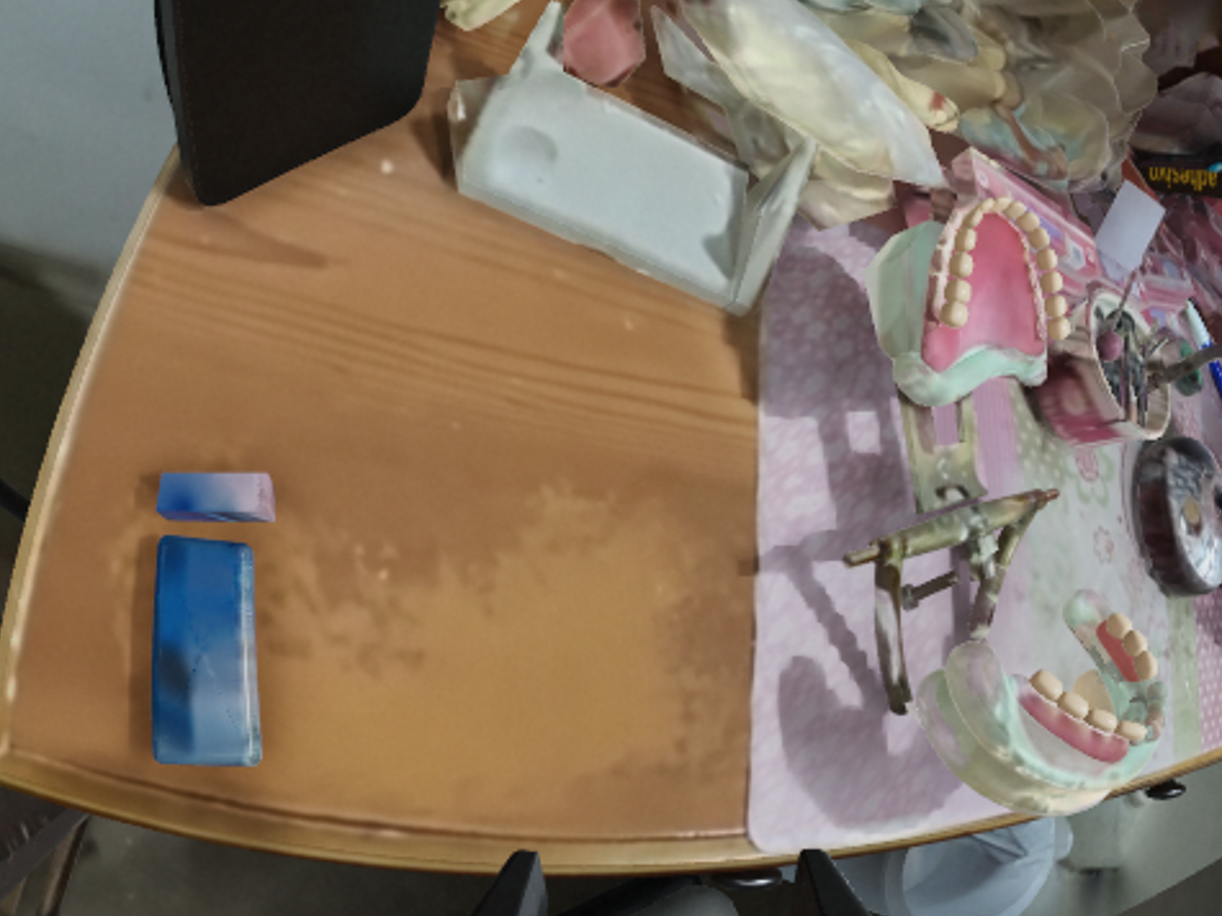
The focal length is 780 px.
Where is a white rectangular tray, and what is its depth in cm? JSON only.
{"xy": [541, 122], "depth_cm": 22.9}
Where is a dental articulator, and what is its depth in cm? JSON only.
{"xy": [1112, 737], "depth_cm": 16.3}
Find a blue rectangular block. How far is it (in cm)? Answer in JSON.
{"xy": [191, 644], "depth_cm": 13.7}
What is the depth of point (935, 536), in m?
0.213
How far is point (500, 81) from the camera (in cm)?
22.6
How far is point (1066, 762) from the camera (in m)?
0.162
